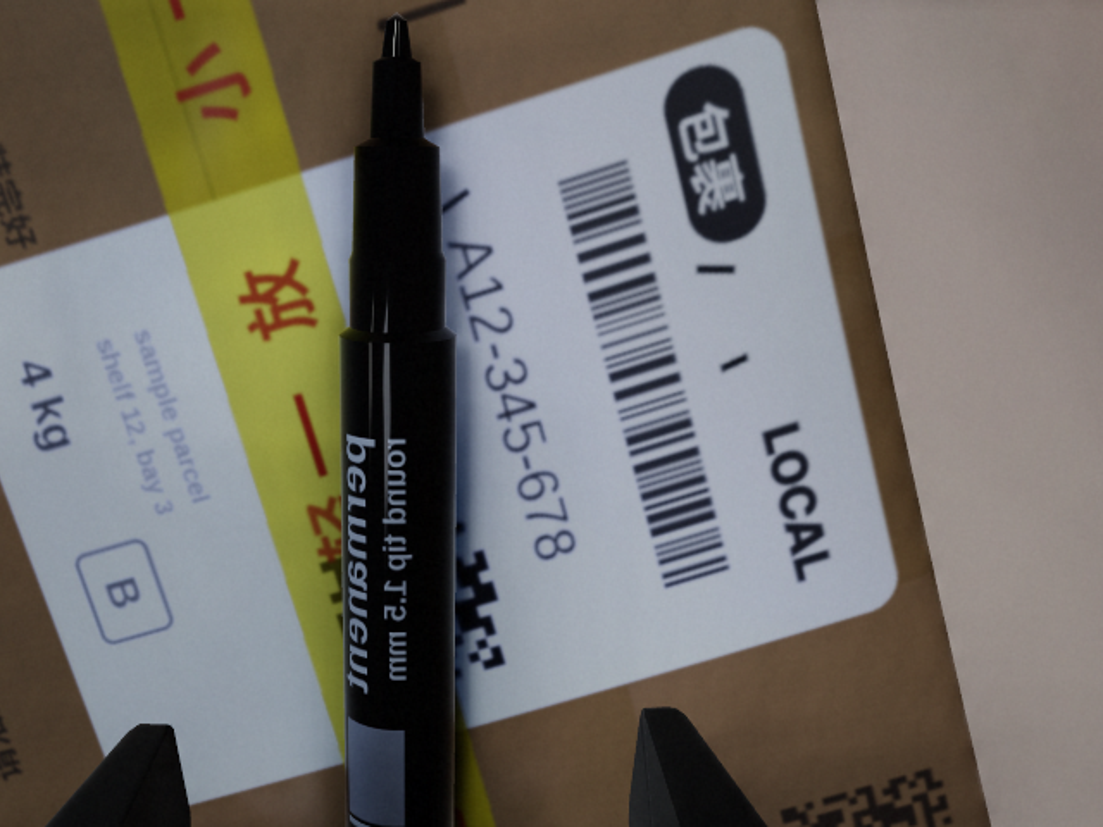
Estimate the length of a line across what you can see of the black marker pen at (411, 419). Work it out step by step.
True size: about 1.4 cm
Opposite edges: (339, 419), (456, 419)
Apparent size = 456 - 339 = 117 px
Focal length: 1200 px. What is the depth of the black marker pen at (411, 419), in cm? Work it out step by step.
Distance from the camera = focal length * true size / apparent size = 1200 * 1.4 / 117 = 14.4 cm
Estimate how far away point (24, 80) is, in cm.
14.4
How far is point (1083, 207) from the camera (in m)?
0.250
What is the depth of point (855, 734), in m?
0.163
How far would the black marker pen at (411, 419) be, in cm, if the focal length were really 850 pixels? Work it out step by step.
Distance from the camera = focal length * true size / apparent size = 850 * 1.4 / 117 = 10.2 cm
